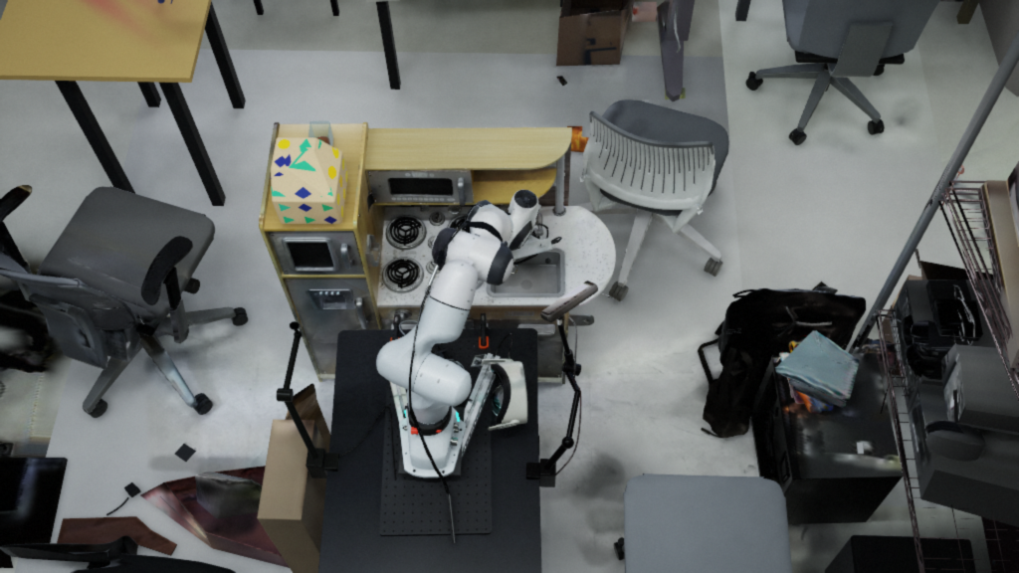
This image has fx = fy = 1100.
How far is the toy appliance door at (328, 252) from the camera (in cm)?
326.1
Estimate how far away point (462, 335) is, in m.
3.303
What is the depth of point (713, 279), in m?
4.210
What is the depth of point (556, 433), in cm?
389.7
